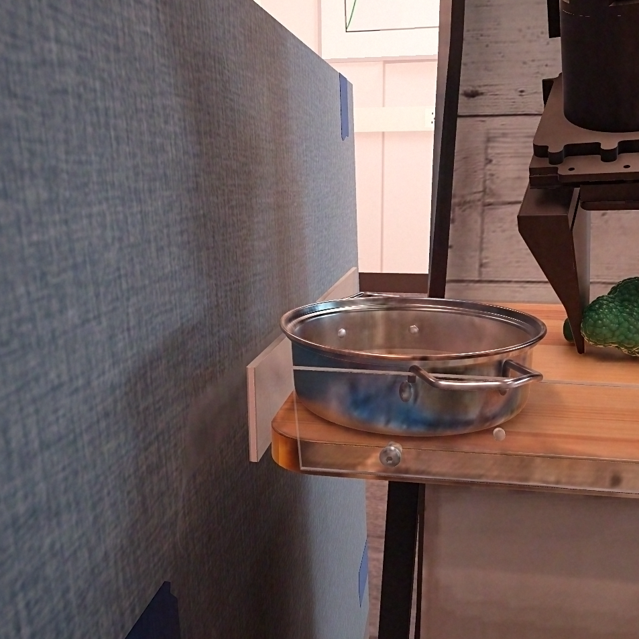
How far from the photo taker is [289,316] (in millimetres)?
268

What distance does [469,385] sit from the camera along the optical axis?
188 mm

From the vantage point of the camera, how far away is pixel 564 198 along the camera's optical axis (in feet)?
0.942

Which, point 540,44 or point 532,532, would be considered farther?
point 540,44

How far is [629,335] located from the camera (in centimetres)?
29.9

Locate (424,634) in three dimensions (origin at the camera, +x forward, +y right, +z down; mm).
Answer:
(256, 40, 120)

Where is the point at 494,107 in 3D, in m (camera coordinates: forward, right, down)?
(0.421, 0.109, -0.131)

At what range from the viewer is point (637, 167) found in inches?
10.11

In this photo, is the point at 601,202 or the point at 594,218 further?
the point at 594,218

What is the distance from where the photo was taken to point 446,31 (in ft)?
1.276

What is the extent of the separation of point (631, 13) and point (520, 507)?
0.180m

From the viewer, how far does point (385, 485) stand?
131.3 cm

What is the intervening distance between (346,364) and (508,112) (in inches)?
10.52

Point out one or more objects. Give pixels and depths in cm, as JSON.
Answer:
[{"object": "silver metal pot", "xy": [391, 317], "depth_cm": 30.2}, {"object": "green vegetable", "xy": [610, 324], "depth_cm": 29.9}]

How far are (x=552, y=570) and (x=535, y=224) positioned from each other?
13.7 centimetres

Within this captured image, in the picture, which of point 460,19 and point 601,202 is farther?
point 460,19

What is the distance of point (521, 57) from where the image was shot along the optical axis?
0.412 m
